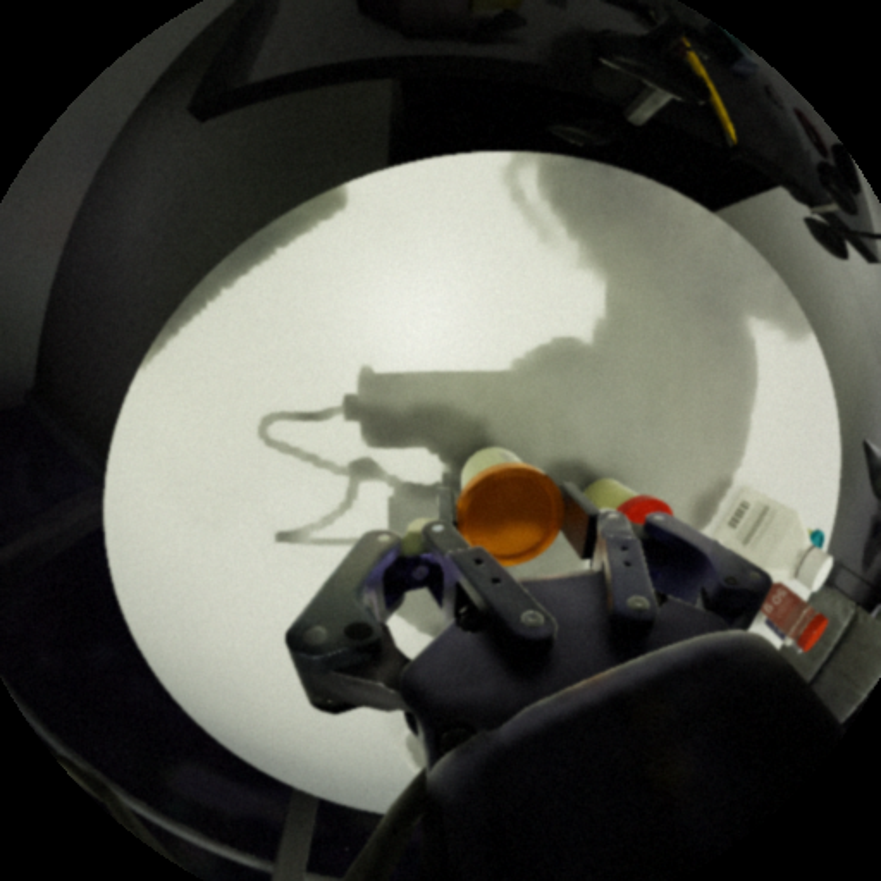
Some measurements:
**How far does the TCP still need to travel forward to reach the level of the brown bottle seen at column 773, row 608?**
1.0 cm.

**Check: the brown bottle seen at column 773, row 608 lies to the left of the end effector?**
No.

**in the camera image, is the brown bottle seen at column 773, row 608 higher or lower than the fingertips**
Lower.

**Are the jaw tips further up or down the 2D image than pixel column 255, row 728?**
Up.

